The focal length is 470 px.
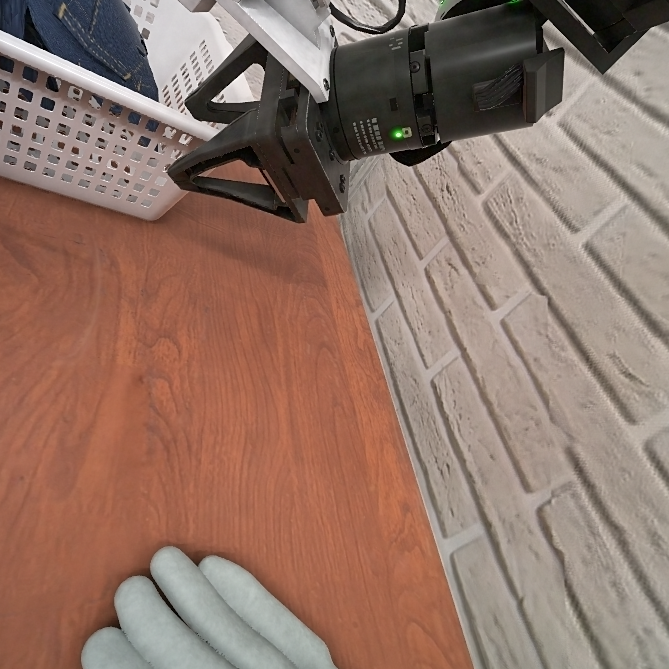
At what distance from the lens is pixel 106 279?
31.4 cm

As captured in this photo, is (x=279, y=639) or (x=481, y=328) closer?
(x=279, y=639)

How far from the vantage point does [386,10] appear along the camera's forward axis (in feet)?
1.823

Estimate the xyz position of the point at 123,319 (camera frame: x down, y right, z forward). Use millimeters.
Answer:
(-9, -134, 301)

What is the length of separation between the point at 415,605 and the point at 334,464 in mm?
100

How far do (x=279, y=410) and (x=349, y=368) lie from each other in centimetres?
9.7

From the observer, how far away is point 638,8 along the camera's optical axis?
0.185 metres

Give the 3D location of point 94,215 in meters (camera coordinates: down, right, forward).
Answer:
(-0.087, -0.174, 0.346)

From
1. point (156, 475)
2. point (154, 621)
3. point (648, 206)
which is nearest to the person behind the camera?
point (154, 621)

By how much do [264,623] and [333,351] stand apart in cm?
22.9

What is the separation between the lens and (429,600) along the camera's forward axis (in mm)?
295

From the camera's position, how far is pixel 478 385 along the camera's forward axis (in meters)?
0.405

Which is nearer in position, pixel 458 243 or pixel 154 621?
pixel 154 621

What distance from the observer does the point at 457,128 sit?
0.784 feet

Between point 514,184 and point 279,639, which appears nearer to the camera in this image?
point 279,639

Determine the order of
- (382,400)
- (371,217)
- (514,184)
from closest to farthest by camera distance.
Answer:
(382,400) → (514,184) → (371,217)

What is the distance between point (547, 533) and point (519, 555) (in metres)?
0.029

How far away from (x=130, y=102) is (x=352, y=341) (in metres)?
0.254

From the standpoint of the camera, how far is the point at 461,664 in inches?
10.95

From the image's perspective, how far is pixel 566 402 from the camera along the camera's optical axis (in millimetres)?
335

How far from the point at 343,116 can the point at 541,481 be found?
281 millimetres

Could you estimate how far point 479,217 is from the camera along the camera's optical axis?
1.504 ft

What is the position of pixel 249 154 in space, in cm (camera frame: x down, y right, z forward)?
(-9.4, -4.4, 24.8)
